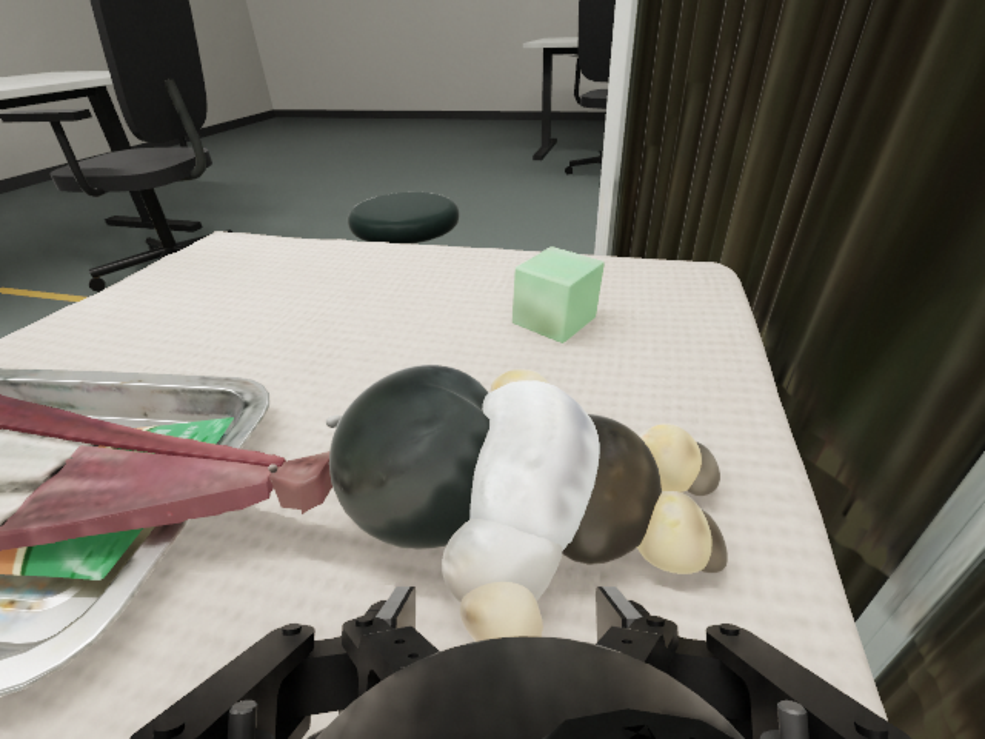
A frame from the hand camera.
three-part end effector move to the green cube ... right by 0.03 metres, up by 0.18 metres, forward by 0.17 metres
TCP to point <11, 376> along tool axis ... 0.15 metres
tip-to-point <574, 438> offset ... right by 0.03 metres, up by 0.06 metres, forward by 0.03 metres
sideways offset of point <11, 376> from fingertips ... left by 0.33 metres
